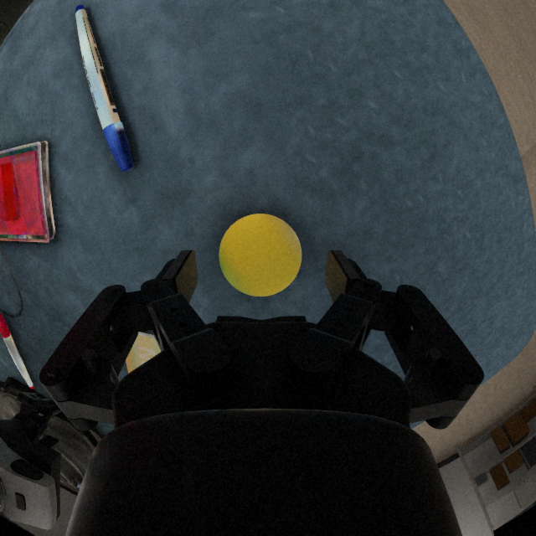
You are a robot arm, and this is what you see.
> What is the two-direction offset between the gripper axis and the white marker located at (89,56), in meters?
left by 0.116 meters, then up by 0.144 meters
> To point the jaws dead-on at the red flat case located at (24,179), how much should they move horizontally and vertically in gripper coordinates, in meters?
left by 0.193 meters, then up by 0.066 meters
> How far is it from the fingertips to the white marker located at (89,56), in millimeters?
approx. 187 millimeters
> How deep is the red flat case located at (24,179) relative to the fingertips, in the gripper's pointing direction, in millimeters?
approx. 26 millimeters
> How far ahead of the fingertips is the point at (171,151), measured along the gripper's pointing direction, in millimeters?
approx. 37 millimeters
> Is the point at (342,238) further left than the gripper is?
no
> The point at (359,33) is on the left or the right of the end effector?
right
